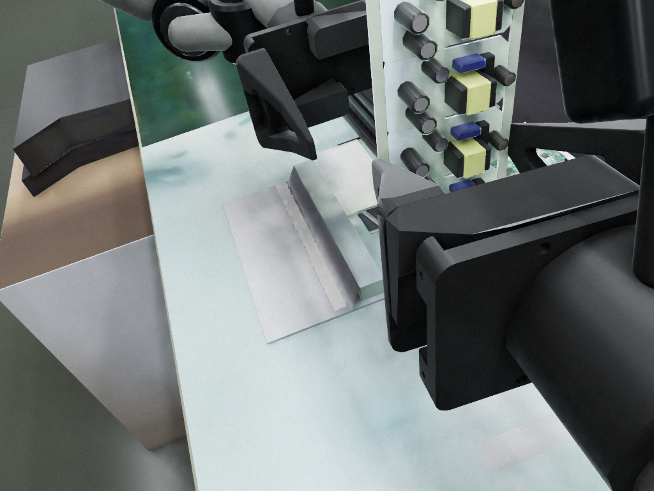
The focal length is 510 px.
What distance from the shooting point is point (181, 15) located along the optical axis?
43.0cm

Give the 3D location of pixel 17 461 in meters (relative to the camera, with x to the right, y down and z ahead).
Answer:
(-0.729, 0.510, 1.210)

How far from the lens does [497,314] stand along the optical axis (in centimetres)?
14.7

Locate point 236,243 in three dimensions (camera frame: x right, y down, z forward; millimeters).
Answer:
(-88, -2, 499)

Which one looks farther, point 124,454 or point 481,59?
point 124,454

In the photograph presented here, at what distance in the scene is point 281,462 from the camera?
34.5cm

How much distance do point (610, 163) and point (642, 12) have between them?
103 millimetres

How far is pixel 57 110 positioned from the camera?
36.67 inches

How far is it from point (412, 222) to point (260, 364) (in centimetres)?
28.5

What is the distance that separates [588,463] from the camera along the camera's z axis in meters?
0.314

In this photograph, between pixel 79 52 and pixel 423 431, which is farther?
pixel 79 52

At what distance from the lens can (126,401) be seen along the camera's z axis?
3.391 feet

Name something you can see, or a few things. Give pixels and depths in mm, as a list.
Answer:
- bent black slabs (64,119): 916 mm

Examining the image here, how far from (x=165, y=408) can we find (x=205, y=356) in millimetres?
766

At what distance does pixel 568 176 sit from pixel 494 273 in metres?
0.042

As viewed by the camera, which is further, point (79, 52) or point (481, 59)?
point (79, 52)

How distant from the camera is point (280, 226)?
0.506 meters

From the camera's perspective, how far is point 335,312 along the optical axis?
1.382 ft
